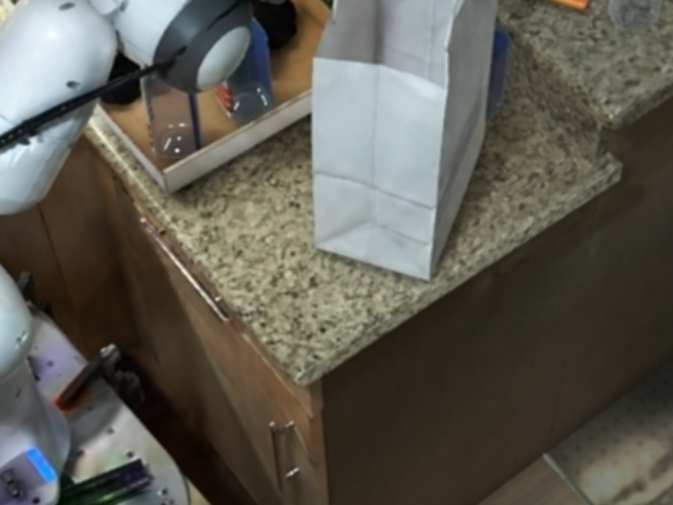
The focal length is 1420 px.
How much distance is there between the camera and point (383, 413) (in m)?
1.912

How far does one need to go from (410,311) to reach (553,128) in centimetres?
32.3

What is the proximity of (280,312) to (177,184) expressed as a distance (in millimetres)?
221

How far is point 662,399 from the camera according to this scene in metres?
2.541

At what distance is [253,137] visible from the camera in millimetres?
1788

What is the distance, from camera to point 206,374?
7.085 feet

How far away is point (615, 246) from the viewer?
2025 mm

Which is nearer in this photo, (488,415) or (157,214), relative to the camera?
(157,214)

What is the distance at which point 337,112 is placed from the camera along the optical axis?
4.914 ft

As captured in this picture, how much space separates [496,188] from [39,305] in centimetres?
58.7

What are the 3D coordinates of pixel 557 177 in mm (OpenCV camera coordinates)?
(277, -94, 1765)

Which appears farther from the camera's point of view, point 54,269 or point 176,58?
point 54,269

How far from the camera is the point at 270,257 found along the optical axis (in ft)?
5.611

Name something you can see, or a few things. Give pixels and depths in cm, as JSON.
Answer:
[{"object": "cabinet", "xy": [285, 439], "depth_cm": 194.3}, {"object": "white paper bag", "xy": [431, 54], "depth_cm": 169.5}]

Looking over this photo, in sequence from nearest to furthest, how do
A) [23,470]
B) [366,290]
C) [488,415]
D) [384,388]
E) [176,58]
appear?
[176,58] < [23,470] < [366,290] < [384,388] < [488,415]

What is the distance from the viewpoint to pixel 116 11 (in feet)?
4.121

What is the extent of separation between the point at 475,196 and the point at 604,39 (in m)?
0.254

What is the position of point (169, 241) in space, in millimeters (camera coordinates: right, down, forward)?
(-221, -16, 1922)
